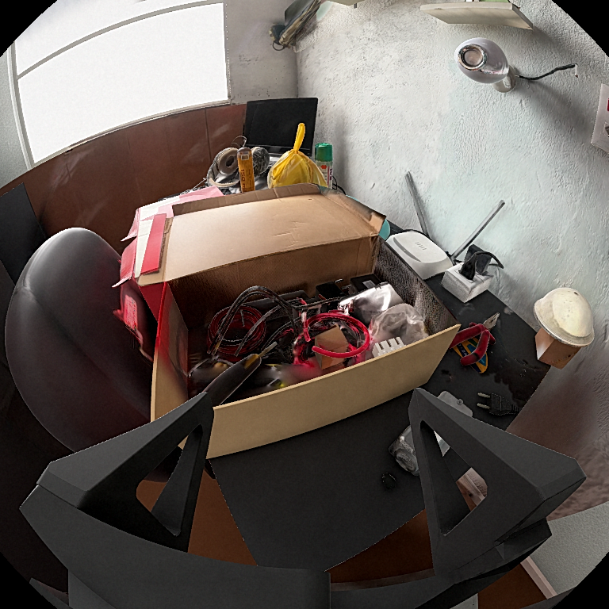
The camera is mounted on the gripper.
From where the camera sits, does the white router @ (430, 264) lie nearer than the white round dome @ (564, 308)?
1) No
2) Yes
1) No
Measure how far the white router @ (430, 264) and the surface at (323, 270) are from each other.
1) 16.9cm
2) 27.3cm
2) 27.3cm
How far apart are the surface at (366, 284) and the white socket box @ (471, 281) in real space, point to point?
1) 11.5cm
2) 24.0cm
2) 24.0cm
